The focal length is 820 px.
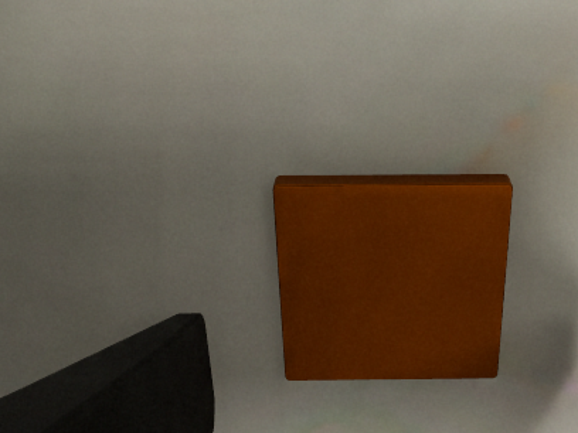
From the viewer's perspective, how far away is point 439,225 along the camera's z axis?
87 mm

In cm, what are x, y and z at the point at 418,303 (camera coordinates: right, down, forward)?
(1.5, 1.0, 9.2)

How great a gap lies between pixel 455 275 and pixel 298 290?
0.058ft

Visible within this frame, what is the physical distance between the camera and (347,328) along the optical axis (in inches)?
3.70

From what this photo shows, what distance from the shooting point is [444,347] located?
0.094 m

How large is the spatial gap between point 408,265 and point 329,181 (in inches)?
0.51

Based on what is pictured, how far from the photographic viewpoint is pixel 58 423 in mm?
54

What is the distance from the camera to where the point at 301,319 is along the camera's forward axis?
0.094 metres

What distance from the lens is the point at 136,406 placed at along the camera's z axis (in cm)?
6.7

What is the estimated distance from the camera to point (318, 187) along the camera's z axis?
0.285ft

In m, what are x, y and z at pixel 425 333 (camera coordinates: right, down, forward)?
(0.016, 0.014, 0.093)

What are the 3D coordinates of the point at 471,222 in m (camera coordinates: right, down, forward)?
(0.020, 0.001, 0.087)

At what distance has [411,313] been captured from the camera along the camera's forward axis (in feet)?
0.303

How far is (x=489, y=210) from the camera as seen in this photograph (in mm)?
86

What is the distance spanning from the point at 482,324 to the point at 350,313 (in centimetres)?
1.5

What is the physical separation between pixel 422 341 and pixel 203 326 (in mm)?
25
